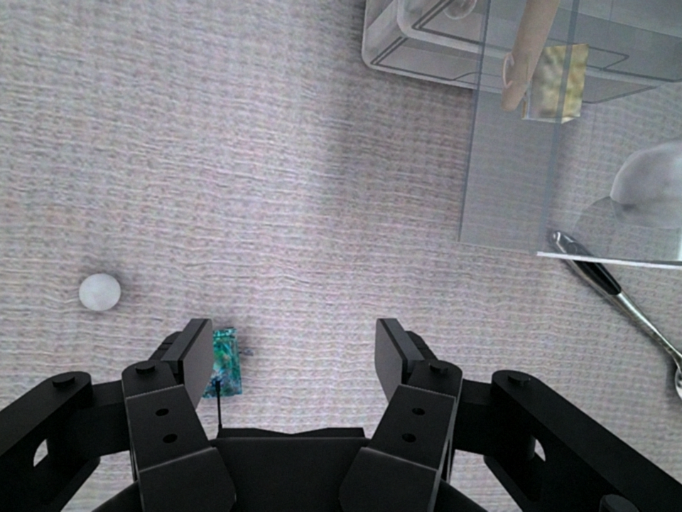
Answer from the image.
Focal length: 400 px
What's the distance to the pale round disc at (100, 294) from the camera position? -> 24.1 centimeters.
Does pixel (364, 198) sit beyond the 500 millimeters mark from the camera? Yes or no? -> No.
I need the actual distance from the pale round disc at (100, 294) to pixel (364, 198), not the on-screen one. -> 20.0 centimeters.
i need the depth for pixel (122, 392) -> 9.9 centimeters.
